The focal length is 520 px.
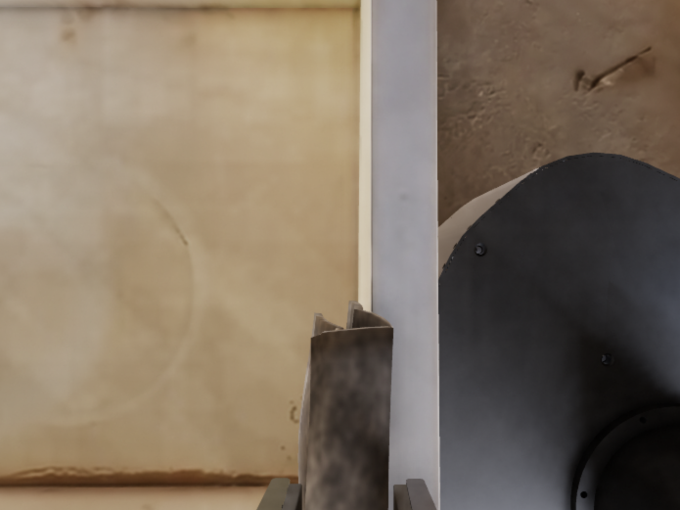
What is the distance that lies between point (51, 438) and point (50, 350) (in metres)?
0.059

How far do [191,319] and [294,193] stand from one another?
0.112 m

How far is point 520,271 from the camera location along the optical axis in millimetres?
495

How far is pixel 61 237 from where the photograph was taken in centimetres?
35.9

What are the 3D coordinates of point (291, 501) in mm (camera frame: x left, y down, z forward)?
(11, 55, 115)

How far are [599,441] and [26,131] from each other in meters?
0.543

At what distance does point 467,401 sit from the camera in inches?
19.55

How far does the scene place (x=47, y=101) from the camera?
36.0cm

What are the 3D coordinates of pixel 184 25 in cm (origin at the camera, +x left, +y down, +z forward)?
(10.7, -15.7, 35.7)

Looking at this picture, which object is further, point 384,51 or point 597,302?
point 597,302

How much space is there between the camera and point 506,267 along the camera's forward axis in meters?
0.496

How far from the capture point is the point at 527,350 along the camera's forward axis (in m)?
0.495

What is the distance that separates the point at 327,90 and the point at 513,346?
30.2 centimetres

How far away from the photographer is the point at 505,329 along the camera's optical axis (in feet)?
1.626

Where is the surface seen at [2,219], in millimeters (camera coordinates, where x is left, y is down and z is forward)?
(230, -24, 360)

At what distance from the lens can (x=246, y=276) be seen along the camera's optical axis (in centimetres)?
35.6

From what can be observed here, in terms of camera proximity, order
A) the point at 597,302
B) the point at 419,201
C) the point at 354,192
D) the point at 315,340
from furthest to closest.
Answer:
1. the point at 597,302
2. the point at 354,192
3. the point at 419,201
4. the point at 315,340

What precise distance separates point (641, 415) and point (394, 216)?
464mm

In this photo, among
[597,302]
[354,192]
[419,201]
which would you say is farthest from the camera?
[597,302]

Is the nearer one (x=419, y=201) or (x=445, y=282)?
(x=419, y=201)

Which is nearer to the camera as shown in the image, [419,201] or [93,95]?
[419,201]

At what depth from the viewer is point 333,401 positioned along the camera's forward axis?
0.107 meters

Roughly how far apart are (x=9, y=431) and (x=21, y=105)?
0.730 feet
